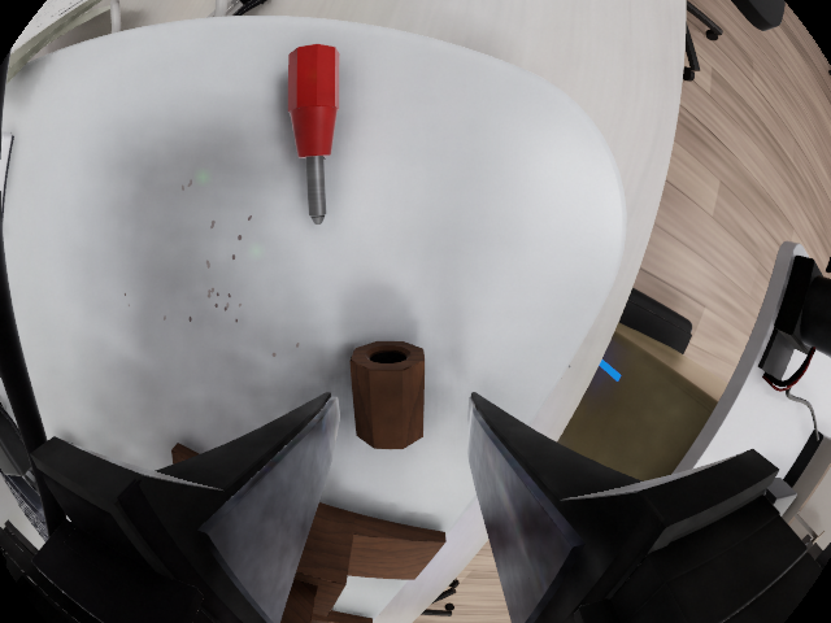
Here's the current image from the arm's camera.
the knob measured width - 0.020 metres
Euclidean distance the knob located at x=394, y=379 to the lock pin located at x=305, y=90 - 0.077 metres
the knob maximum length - 0.031 metres
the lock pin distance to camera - 0.067 metres
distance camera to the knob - 0.082 metres
